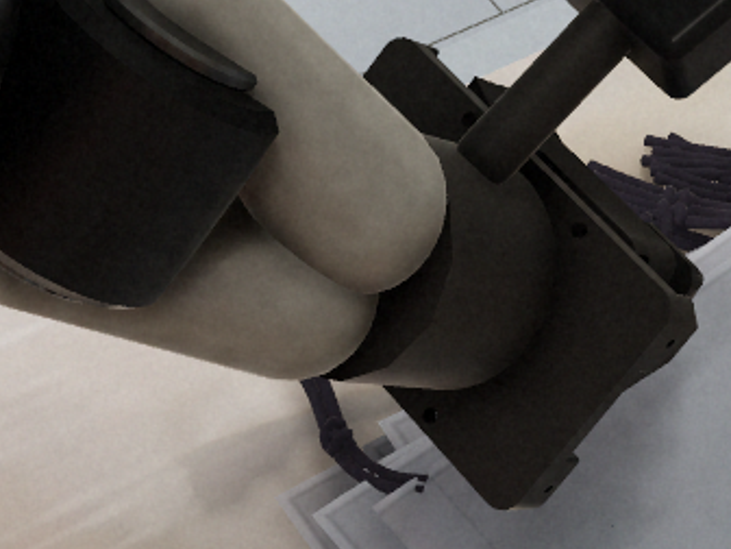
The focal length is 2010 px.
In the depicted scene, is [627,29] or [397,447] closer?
[627,29]

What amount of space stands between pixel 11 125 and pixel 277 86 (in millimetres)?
51

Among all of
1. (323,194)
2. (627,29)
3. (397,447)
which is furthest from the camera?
(397,447)

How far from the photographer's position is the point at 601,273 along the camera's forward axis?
0.448 metres

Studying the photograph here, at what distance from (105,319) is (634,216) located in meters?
0.134

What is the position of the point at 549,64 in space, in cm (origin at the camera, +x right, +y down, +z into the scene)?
(4.0, -4.6, 43.7)

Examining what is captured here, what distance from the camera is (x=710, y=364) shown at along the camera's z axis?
0.555 metres

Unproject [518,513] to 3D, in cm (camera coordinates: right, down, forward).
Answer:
(4.1, 6.3, 53.1)

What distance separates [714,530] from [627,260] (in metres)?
0.113

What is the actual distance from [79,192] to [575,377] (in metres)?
0.128

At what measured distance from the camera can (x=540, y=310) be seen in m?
0.452

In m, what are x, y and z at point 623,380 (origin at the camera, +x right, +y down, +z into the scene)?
(0.057, 0.023, 0.444)

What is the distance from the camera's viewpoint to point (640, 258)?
449 mm

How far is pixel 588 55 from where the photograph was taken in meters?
0.435

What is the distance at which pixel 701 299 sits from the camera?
56.7 cm

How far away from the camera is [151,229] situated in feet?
1.268

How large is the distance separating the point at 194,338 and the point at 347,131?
54 mm

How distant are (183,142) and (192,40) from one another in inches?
0.79

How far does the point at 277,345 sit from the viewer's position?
41.5cm

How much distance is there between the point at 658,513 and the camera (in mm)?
529

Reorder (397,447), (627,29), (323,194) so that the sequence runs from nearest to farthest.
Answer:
(323,194) < (627,29) < (397,447)
